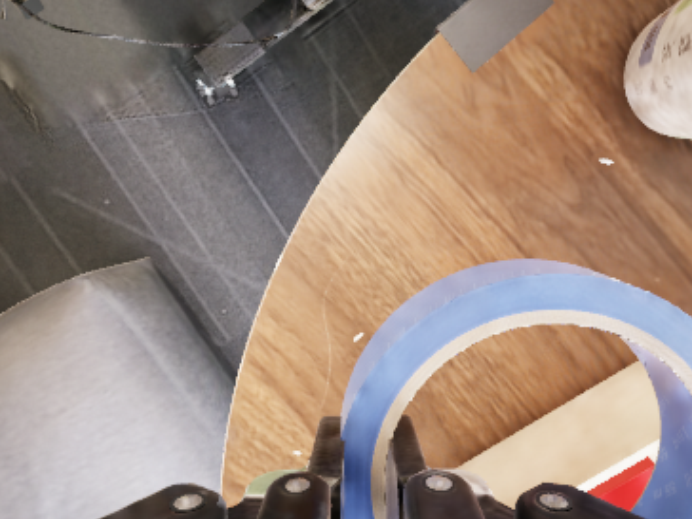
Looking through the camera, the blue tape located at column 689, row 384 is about 12 cm away.
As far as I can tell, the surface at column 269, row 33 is 110 cm from the camera.
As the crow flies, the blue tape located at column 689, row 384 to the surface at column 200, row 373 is 112 cm.
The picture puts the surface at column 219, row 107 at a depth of 128 cm.
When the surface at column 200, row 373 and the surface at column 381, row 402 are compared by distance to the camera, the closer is the surface at column 381, row 402.
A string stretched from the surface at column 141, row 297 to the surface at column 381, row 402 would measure 110 cm.
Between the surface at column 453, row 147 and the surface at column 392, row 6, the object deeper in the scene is the surface at column 392, row 6.
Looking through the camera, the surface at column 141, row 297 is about 114 cm away.
